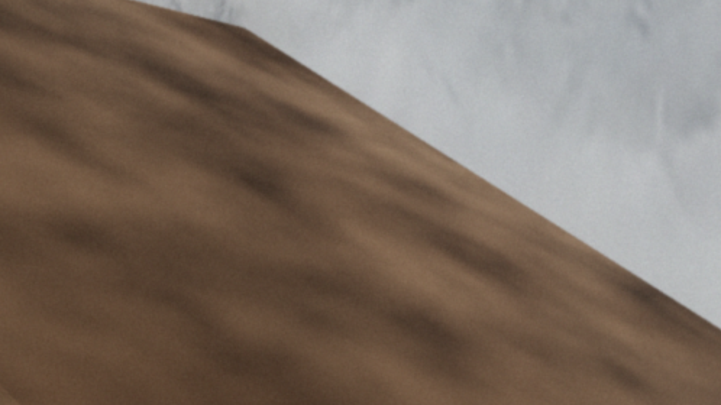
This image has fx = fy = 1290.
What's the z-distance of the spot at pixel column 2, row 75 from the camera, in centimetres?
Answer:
It's about 29.7 centimetres away.
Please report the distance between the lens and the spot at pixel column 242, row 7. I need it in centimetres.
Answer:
Somewhere near 74.2 centimetres.
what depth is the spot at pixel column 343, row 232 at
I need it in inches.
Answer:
12.0 inches or so.
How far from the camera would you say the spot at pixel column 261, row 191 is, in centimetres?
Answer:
Roughly 30.4 centimetres.
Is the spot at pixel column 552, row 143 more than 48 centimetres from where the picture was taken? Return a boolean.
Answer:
True
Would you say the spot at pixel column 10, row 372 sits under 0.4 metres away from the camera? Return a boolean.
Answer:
True
